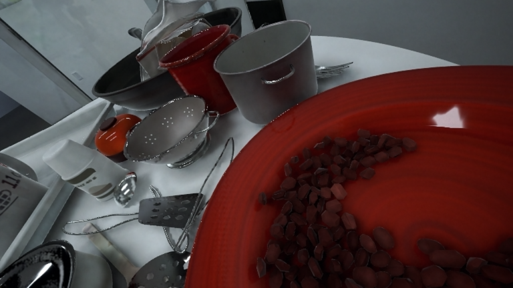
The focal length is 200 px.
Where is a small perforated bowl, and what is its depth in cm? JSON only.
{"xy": [168, 135], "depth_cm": 24.3}
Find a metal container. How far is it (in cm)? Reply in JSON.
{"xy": [269, 60], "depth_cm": 23.9}
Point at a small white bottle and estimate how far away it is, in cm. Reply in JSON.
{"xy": [95, 169], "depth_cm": 20.2}
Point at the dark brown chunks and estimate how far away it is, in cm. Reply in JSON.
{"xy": [379, 280], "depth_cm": 9.2}
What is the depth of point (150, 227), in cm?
17.4
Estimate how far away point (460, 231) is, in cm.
9.9
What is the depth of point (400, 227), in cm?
10.8
